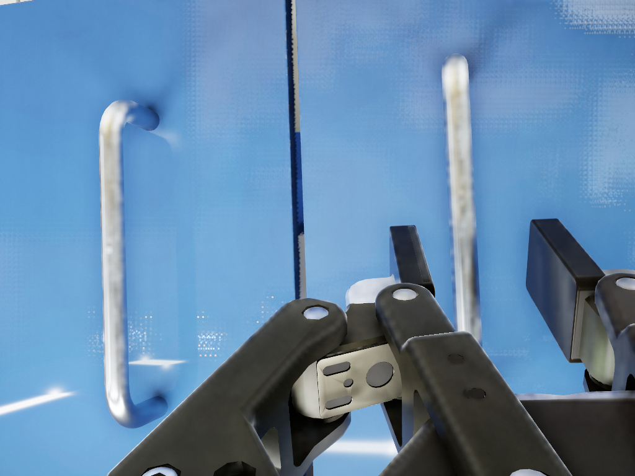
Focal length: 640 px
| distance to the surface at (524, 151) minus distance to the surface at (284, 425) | 9.0 cm |
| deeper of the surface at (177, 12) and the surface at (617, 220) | The surface at (177, 12) |
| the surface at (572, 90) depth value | 19.7 cm |
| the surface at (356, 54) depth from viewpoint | 21.3 cm |
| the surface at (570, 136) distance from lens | 19.6 cm |
